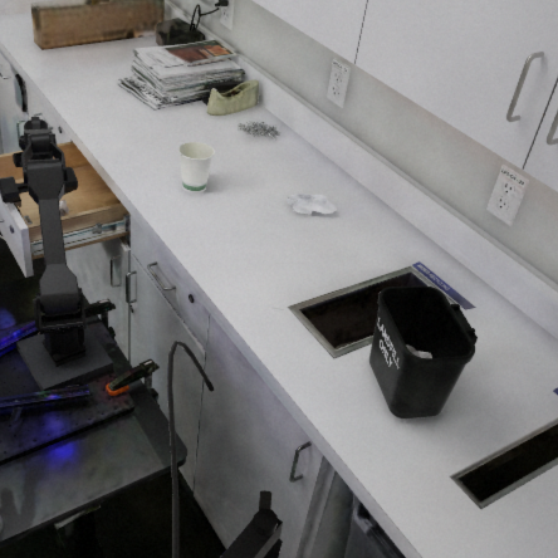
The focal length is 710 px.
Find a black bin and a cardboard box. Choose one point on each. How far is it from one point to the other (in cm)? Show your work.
Black bin: at (420, 380), depth ≈ 119.8 cm
Cardboard box: at (63, 20), depth ≈ 237.2 cm
Difference in the image plane ≈ 135.8 cm
Depth difference = 237.2 − 119.8 = 117.4 cm
Total distance = √(difference in the image plane² + depth difference²) = √(135.8² + 117.4²) = 179.5 cm
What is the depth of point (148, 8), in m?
2.522
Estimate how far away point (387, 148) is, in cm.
182.0
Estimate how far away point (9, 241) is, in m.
1.853
